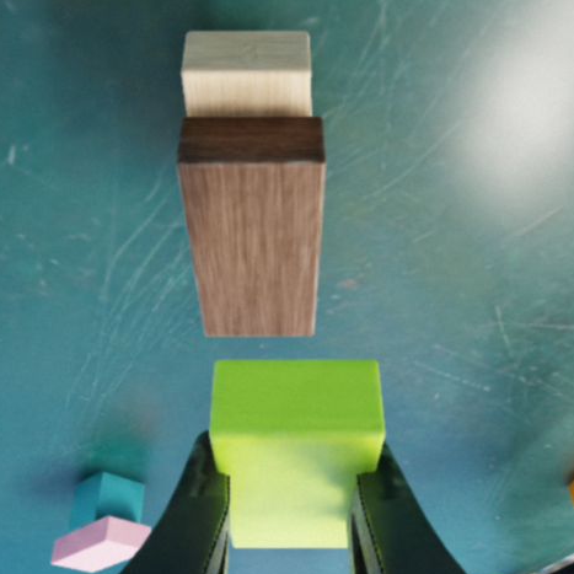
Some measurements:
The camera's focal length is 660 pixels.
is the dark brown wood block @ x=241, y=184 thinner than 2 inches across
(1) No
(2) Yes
2
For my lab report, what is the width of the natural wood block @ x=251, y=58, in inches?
0.7 inches.
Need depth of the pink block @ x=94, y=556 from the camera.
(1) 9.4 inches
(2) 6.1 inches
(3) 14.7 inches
3
